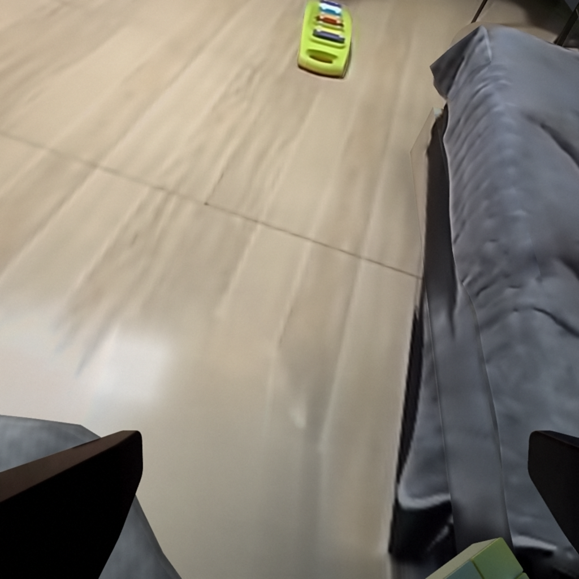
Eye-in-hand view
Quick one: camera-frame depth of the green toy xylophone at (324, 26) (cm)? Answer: Roughly 140.5 cm.
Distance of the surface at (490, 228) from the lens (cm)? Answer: Roughly 71.0 cm.
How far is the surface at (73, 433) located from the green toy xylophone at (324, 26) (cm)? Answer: Approximately 144.5 cm.
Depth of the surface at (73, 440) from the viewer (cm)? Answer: About 34.1 cm.
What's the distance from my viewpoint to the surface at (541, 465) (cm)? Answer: Looks like 9.3 cm.
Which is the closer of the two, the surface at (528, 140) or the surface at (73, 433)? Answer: The closer one is the surface at (73, 433).
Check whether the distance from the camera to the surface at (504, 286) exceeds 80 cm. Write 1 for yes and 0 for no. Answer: 0
